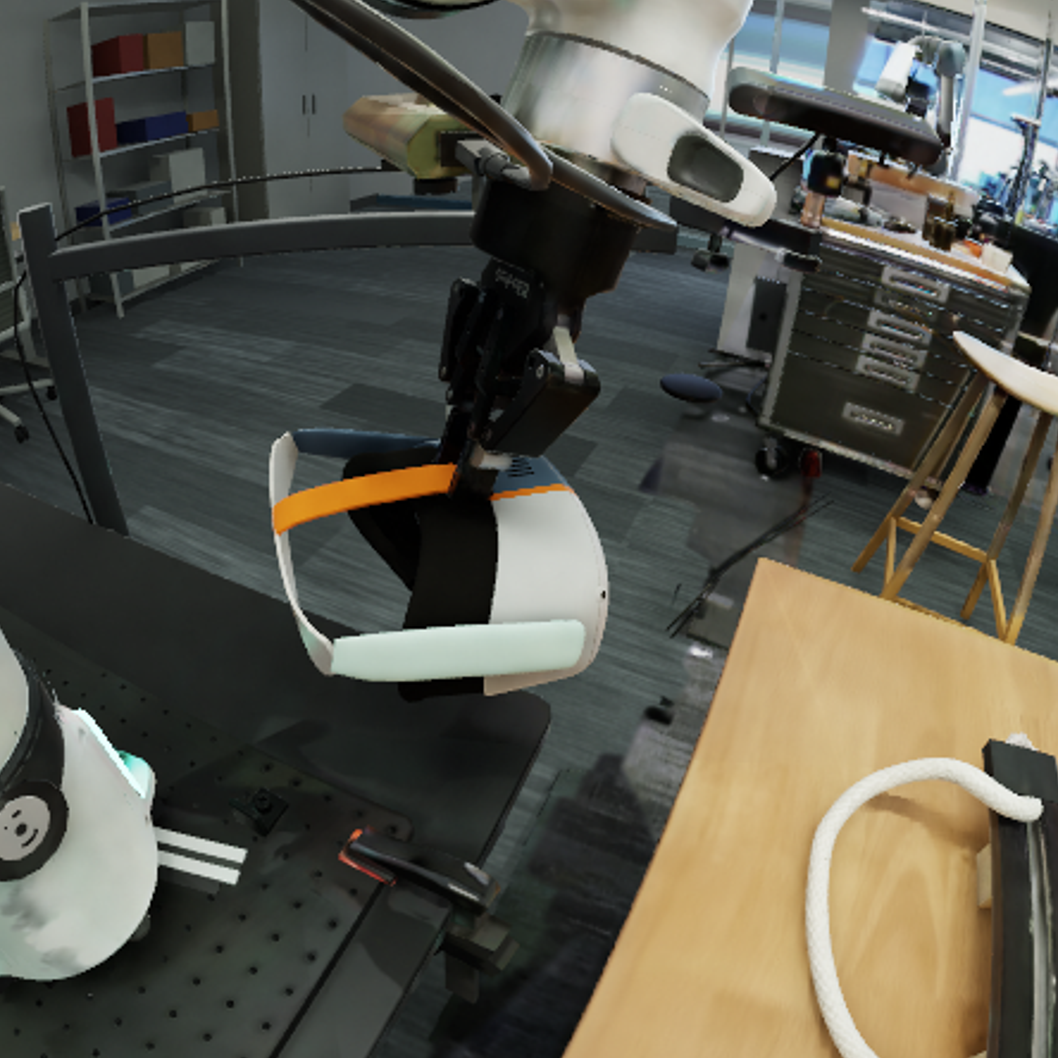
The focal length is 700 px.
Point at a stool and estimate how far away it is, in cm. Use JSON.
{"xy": [1028, 380], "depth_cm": 112.0}
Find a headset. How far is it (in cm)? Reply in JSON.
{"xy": [542, 563], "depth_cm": 34.4}
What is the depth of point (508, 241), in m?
0.276
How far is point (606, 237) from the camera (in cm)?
27.4
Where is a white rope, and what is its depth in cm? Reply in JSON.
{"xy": [820, 851], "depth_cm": 40.2}
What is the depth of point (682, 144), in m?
0.234
